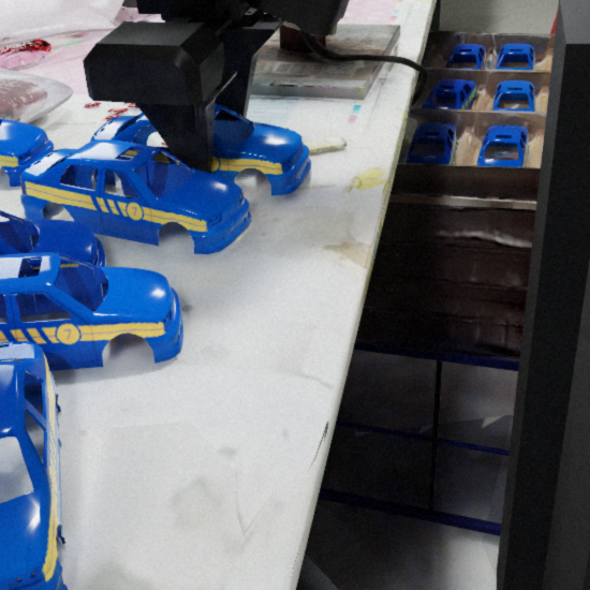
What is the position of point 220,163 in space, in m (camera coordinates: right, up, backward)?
(-0.043, 0.075, -0.560)

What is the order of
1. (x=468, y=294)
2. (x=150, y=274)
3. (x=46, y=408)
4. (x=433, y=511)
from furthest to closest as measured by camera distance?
1. (x=433, y=511)
2. (x=468, y=294)
3. (x=150, y=274)
4. (x=46, y=408)

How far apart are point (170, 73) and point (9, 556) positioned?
248 mm

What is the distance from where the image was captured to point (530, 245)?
1085 millimetres

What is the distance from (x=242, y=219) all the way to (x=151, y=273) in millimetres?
92

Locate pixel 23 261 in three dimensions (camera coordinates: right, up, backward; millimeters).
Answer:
(-125, 16, -443)

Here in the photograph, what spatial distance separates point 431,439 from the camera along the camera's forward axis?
1.27m

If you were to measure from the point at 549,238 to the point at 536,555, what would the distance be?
380mm

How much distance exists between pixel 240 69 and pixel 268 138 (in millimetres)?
49

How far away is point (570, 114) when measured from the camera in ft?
2.68

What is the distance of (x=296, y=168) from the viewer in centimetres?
56.3

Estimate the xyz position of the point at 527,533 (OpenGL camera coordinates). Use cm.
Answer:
(24.3, -25.1, -105.7)

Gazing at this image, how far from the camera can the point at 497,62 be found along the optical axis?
137.3 cm

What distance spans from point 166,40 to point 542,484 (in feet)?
2.32

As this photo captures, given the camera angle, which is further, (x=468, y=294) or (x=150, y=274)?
(x=468, y=294)

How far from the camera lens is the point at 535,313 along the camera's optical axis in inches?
36.17

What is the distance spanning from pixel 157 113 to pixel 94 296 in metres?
0.12

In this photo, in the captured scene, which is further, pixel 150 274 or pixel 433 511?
pixel 433 511

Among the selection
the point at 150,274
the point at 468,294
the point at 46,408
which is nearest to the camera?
the point at 46,408

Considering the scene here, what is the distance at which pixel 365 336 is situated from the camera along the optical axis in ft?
3.96

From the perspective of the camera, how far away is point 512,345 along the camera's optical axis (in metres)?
1.16

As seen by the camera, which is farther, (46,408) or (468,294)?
(468,294)

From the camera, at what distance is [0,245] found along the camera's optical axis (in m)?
0.46
